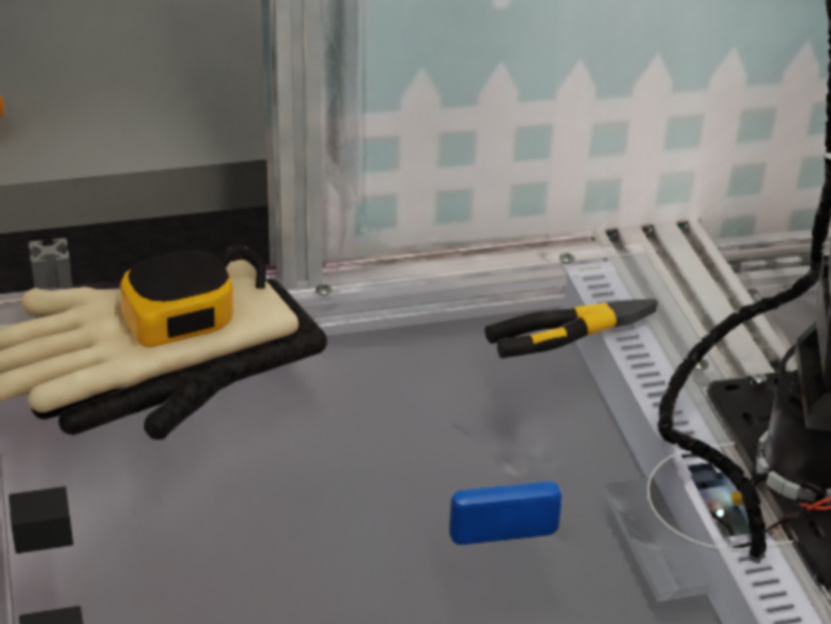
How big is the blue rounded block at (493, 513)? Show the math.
Physical size ~ 6.8 cm
Opposite edges: (449, 519), (560, 506)
Size in pixels = sqrt((560 - 449)**2 + (519 - 506)**2) = 112 px
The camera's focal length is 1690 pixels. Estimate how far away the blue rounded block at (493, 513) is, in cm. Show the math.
Distance = focal length * physical size / size in pixels = 1690 * 6.8 / 112 = 102.6 cm
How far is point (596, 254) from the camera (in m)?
1.30
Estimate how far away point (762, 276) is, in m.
1.31
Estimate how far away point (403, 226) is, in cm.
127.7
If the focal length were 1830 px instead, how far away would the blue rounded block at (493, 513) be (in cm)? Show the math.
Distance = focal length * physical size / size in pixels = 1830 * 6.8 / 112 = 111.1 cm
